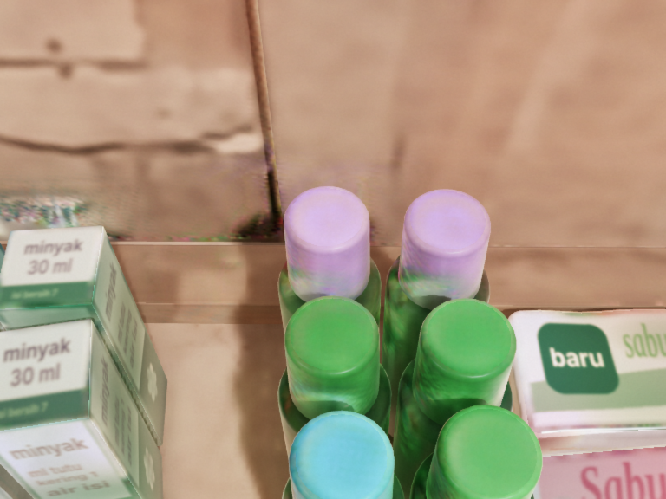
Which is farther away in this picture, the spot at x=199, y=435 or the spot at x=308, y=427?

The spot at x=199, y=435.

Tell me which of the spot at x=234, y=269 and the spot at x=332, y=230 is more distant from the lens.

The spot at x=234, y=269.

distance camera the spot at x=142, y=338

0.274 m.

